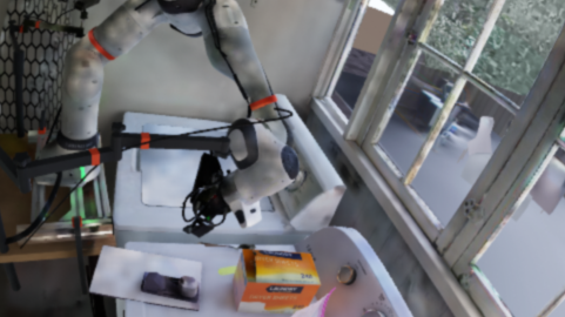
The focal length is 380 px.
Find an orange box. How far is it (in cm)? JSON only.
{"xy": [257, 270], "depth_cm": 83.6}
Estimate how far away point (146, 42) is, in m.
1.347
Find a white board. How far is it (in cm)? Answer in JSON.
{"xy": [132, 265], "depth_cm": 86.9}
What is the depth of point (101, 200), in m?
0.989
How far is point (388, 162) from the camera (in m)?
1.315
